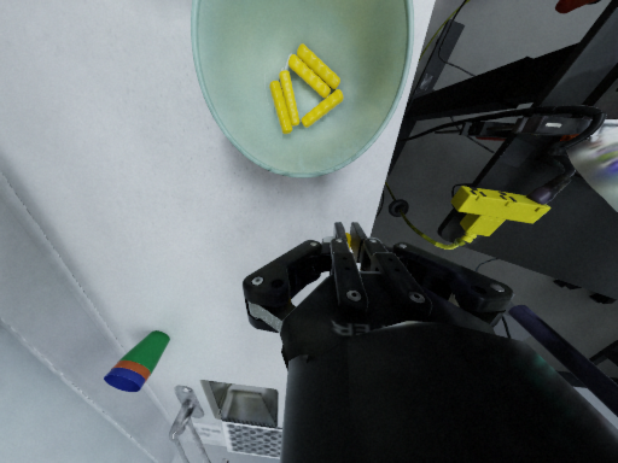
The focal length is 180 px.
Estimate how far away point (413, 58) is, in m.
0.200
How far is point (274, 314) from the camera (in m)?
0.083
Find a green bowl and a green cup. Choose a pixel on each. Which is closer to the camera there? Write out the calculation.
Green bowl: pixel (234, 28), depth ≈ 16.0 cm
Green cup: pixel (127, 375), depth ≈ 38.4 cm
Comparison: 16.0 < 38.4
Answer: green bowl
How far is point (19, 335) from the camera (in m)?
0.344
